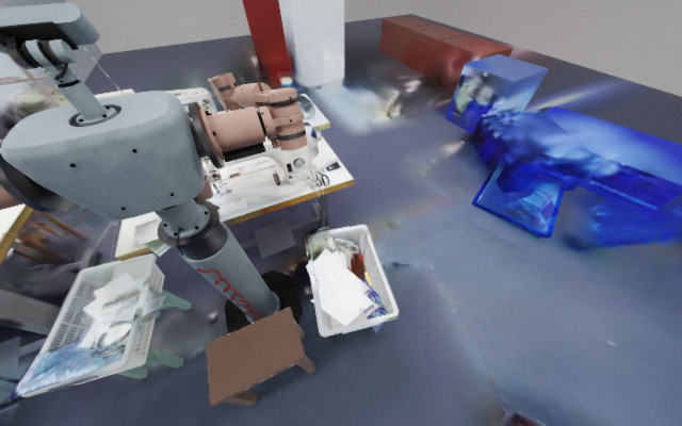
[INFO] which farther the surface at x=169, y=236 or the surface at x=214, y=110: surface at x=214, y=110
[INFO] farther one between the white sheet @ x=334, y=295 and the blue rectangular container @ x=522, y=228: blue rectangular container
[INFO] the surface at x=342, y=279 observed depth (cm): 112.0
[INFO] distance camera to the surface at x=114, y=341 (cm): 95.5
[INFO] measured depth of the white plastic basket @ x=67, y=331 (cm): 98.1
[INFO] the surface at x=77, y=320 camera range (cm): 102.8
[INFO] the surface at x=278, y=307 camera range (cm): 142.7
